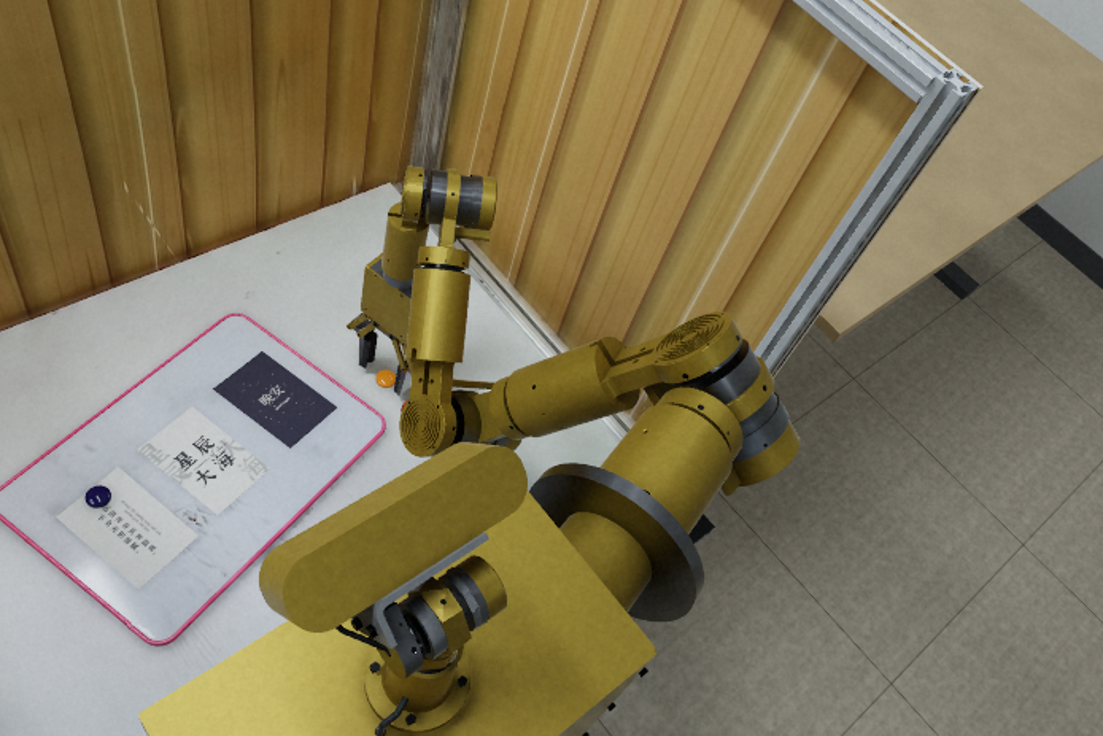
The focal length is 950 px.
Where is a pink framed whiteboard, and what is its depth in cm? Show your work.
Location: (77, 457)
Endpoints: (70, 580), (298, 354)
Size in pixels = sqrt((298 - 70)^2 + (580 - 354)^2) = 321 px
True size: about 41.7 cm
Distance from the camera = focal length * true size / size in pixels = 950 * 41.7 / 321 = 123.4 cm
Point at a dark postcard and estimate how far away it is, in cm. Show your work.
Location: (285, 420)
Endpoints: (237, 370), (314, 428)
Size in pixels = sqrt((314 - 237)^2 + (428 - 370)^2) = 96 px
True size: about 14.3 cm
Distance from the camera = focal length * true size / size in pixels = 950 * 14.3 / 96 = 141.5 cm
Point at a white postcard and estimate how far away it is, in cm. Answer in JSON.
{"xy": [127, 534], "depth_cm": 118.4}
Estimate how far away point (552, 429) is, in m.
1.055
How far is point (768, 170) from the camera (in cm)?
111.4
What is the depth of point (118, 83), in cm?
115.4
